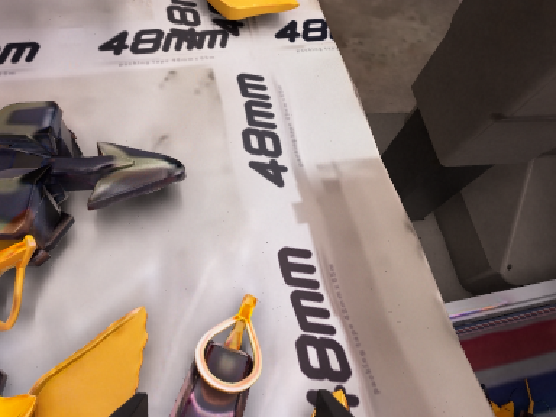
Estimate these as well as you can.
Q1. Guess how far the surface at <278, 254> is from the lens. Give it in cm. Format: JSON
A1. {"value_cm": 22.8}

Q2. Checking: how far is the surface at <164, 65> from my camera right now (cm)? Format: JSON
A2. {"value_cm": 27.9}

Q3. Please tell me the depth of the surface at <133, 274> as seen from the camera. Give it in cm. Format: JSON
A3. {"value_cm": 20.8}

Q4. Give the depth of the surface at <390, 84> relative to the camera. Give it in cm. Format: JSON
A4. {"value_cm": 135.1}

Q5. The surface at <545, 180> closer than the surface at <48, 375>? Format: JSON
A5. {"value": false}

Q6. Find the distance between the surface at <535, 193> and the camera. Give it in cm. Format: JSON
A6. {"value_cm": 67.2}

Q7. How far apart are the surface at <164, 65> and the surface at <390, 84> in real space, point to point (cm)? Format: JSON
A7. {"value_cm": 123.2}

Q8. Measure the surface at <48, 375> to the surface at <133, 274>, straight line. Give it in cm. Format: JSON
A8. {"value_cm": 6.5}

